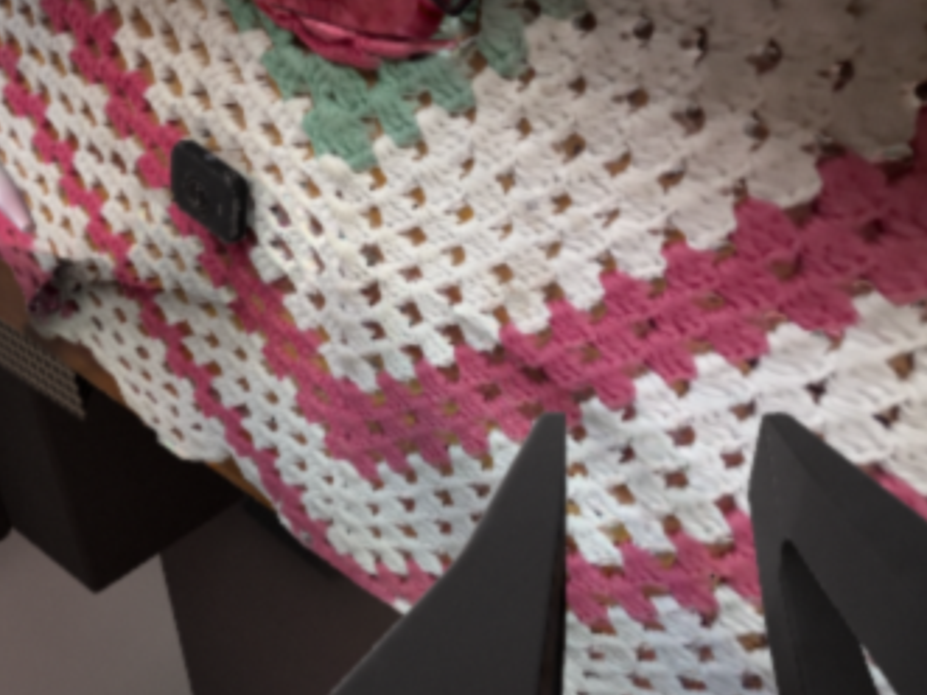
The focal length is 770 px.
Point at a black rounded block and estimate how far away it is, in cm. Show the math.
Position in the image: (205, 189)
Endpoints: (171, 160), (245, 219)
Span in the image = √((245 − 171)² + (219 − 160)²) = 95 px
True span ≈ 4.4 cm
Depth = focal length × true span ÷ span in the image = 770 × 4.4 ÷ 95 = 35.7 cm
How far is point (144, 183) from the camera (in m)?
0.394
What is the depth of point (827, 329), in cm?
23.1
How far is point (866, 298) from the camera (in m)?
0.221
